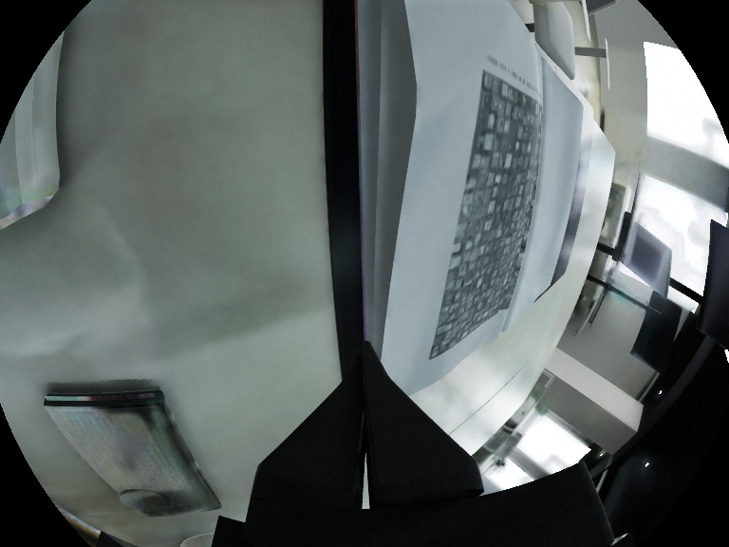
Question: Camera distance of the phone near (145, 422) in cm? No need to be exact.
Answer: About 9 centimetres.

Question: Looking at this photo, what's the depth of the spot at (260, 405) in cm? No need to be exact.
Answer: About 14 centimetres.

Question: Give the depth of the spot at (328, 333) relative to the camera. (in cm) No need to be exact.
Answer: About 14 centimetres.

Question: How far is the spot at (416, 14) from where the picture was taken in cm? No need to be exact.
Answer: About 6 centimetres.

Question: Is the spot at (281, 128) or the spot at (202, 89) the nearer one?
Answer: The spot at (202, 89).

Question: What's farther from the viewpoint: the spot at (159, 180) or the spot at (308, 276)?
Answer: The spot at (308, 276).

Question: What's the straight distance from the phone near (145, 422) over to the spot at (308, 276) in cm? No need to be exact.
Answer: About 12 centimetres.

